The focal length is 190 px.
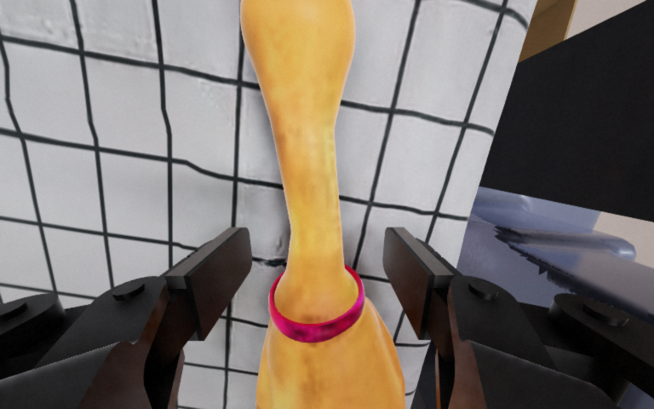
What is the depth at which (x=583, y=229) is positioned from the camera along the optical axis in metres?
0.305

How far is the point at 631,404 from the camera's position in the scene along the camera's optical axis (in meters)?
0.139

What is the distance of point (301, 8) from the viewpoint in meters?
0.055

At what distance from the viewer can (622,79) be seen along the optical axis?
133 millimetres

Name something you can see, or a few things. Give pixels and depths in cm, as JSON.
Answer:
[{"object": "orange rubber chicken", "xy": [305, 72], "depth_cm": 6.2}]

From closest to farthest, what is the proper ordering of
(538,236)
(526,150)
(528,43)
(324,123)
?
(324,123) → (526,150) → (538,236) → (528,43)

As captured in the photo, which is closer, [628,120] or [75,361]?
[75,361]

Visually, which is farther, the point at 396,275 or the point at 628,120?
the point at 628,120

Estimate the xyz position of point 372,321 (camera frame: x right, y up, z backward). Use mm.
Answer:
(22, -56, -91)

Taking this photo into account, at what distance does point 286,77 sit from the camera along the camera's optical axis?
0.208 feet

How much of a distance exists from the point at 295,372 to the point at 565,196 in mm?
238

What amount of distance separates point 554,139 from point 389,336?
22.4 cm

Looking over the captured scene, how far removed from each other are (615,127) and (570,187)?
4.6cm

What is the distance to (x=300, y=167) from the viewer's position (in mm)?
74

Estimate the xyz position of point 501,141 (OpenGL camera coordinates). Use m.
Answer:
(0.205, 0.074, -0.222)

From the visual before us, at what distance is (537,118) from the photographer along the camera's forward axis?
0.186 m

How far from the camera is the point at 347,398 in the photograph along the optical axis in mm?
72
